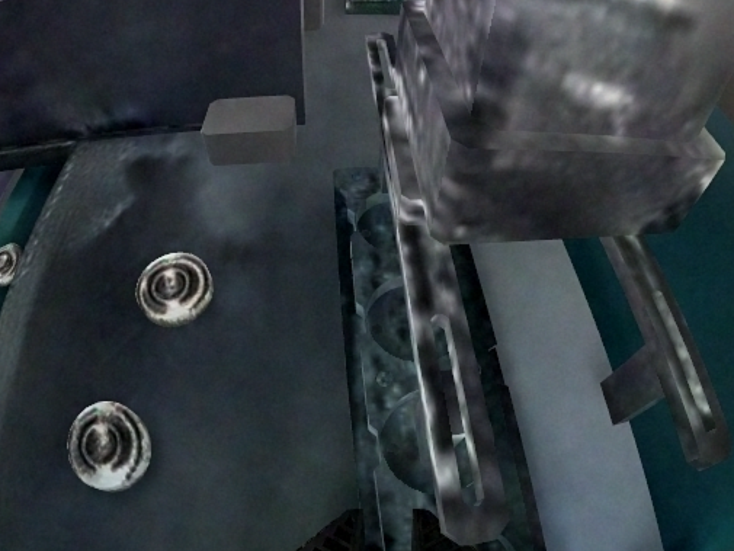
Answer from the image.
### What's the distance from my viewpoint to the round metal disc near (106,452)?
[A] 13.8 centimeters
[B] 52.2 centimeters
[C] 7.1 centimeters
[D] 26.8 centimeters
[A]

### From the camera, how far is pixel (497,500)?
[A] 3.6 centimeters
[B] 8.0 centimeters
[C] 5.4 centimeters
[B]

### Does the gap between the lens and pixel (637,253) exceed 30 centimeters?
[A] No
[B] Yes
[A]

